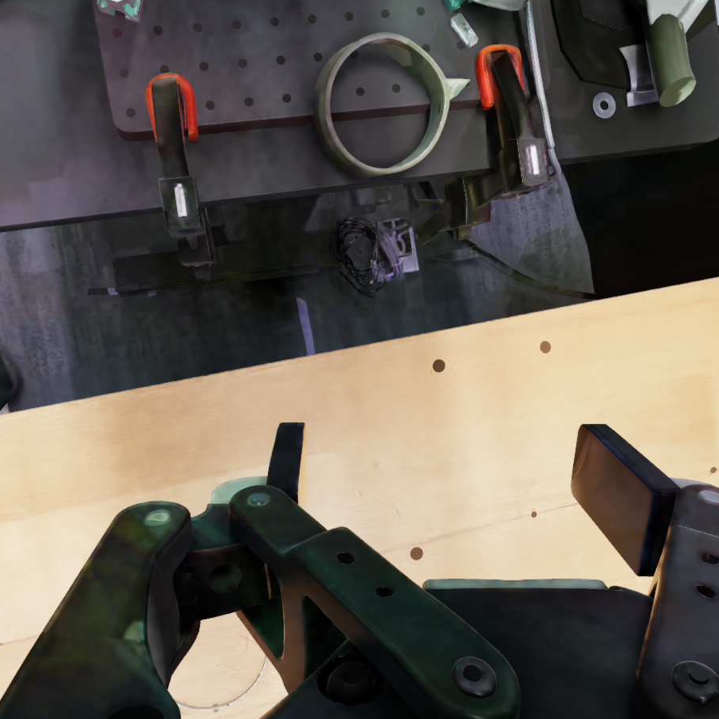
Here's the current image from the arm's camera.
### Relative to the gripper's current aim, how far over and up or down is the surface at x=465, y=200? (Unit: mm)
82 mm right and 60 mm up

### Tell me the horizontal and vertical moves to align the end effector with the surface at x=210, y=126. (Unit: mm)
106 mm left and 108 mm up

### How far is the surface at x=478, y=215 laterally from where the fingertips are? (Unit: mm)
94 mm right

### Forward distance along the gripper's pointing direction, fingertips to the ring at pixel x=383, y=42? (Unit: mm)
about 264 mm

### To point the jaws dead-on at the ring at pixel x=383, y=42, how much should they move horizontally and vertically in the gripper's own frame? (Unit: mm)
7 mm right and 158 mm up

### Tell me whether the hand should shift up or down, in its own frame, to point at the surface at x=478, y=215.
up

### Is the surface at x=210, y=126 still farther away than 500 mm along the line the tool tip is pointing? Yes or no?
no

